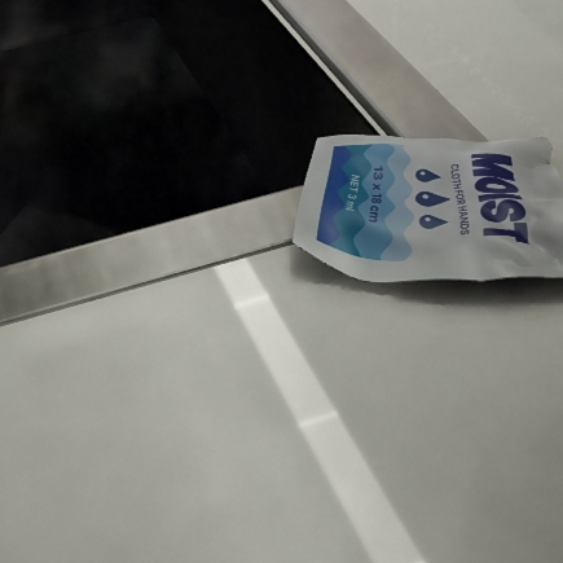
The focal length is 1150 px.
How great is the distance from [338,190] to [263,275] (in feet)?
0.079

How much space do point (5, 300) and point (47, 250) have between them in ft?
1.115

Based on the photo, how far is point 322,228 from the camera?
0.720 feet

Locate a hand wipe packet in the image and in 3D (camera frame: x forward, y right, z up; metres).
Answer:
(445,192), at (0.225, 0.032, 0.017)

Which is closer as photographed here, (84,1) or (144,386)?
(144,386)

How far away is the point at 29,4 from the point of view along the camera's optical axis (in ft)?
1.517

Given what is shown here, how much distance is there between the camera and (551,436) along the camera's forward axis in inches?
7.18

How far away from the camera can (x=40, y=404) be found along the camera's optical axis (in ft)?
0.644

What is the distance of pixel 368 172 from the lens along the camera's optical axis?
0.234 meters

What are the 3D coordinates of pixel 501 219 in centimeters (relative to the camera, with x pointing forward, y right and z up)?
(21.4, 4.1, 1.1)

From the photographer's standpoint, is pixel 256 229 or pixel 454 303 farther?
pixel 256 229

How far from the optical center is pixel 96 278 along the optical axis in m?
0.220

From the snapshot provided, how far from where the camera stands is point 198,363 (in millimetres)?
202

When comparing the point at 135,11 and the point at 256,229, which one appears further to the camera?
the point at 135,11

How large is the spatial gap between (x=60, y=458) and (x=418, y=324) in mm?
67

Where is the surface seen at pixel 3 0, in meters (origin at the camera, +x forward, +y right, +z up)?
(0.458, -0.112, 0.114)

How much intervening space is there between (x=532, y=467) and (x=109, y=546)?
66 millimetres

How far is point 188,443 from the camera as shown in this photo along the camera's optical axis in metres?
0.187
